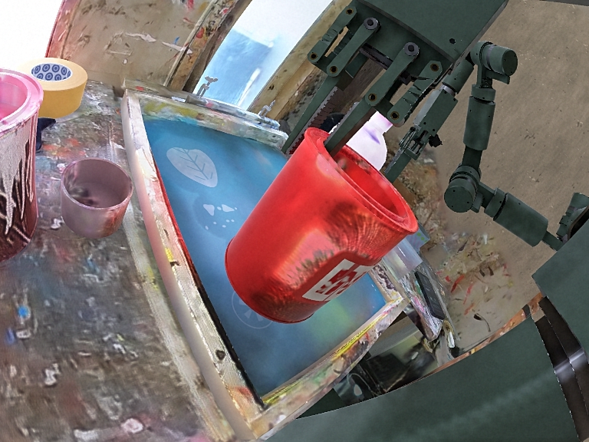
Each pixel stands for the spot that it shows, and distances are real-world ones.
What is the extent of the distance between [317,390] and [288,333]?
8.7cm

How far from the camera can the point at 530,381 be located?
130mm

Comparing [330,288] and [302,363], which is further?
[302,363]

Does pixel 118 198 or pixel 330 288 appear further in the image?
pixel 118 198

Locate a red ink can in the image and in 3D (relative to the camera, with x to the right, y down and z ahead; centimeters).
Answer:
[285,269], at (-0.6, 3.5, 18.7)

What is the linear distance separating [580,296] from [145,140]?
553 mm

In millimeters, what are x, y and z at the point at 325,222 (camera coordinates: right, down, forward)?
(19, 1, 163)

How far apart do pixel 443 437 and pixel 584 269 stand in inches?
9.13

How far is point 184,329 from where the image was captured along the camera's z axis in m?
0.227

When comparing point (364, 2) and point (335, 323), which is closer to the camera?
point (364, 2)

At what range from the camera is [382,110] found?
0.166 m

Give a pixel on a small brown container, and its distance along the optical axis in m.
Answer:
(87, 213), 0.195 m

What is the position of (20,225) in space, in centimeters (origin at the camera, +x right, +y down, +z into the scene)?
(-24.0, 0.4, 14.1)

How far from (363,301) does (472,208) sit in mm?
307

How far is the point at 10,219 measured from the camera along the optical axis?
0.124 m

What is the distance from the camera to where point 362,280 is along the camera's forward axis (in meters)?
0.506

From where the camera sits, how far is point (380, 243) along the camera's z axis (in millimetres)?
168

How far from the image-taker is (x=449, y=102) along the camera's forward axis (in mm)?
418

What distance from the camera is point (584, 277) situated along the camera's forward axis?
148 mm
